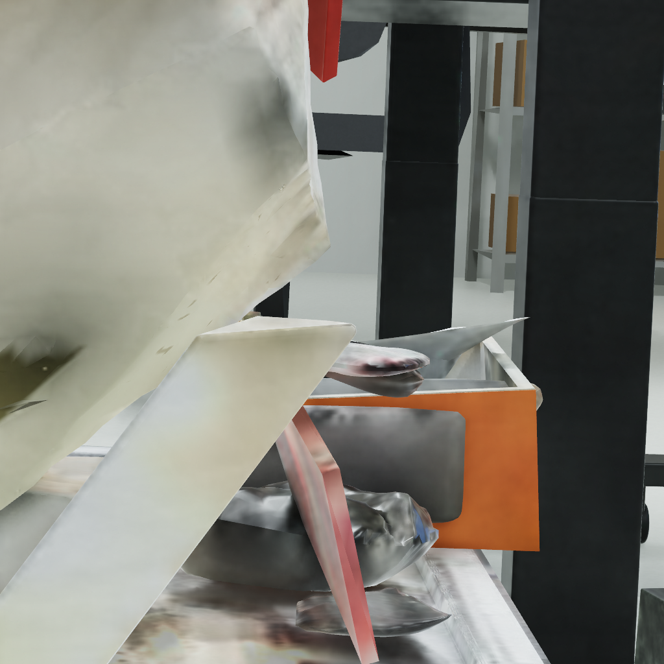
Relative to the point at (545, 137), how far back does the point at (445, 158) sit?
3.3 ft.
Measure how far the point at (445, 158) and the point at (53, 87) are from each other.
5.8 ft.
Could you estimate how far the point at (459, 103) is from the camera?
7.5 ft.
